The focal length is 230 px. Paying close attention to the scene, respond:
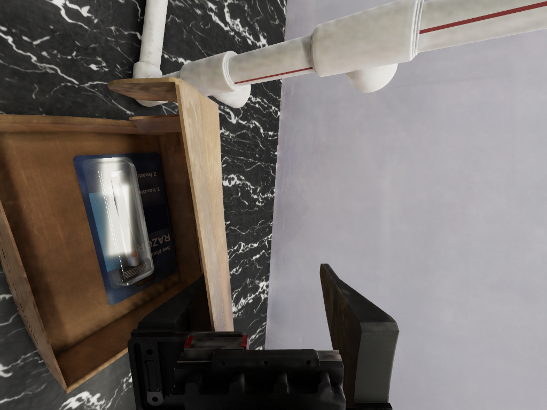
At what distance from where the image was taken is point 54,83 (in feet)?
0.798

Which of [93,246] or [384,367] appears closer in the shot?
[384,367]

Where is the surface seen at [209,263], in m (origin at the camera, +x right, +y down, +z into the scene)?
(-0.033, 0.031, 0.119)

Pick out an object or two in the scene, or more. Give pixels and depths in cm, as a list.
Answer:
- brown box [81,340]: 28.5 cm

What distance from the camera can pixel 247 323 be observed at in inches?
23.36

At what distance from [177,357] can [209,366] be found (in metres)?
0.025

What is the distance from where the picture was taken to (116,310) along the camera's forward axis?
0.317 meters

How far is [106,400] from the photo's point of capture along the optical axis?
32.1 cm

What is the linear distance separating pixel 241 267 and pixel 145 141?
13.54 inches

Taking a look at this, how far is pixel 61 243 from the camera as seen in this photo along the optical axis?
10.16 inches

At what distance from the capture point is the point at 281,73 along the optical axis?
19.1 cm

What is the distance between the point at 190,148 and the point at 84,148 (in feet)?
0.830

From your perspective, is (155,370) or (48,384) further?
(48,384)

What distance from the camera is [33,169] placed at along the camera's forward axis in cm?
23.5

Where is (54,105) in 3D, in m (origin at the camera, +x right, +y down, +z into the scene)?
(-0.236, -0.107, 0.245)

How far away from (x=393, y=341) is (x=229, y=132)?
17.30 inches

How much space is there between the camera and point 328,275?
0.579 feet

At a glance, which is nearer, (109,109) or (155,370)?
(155,370)
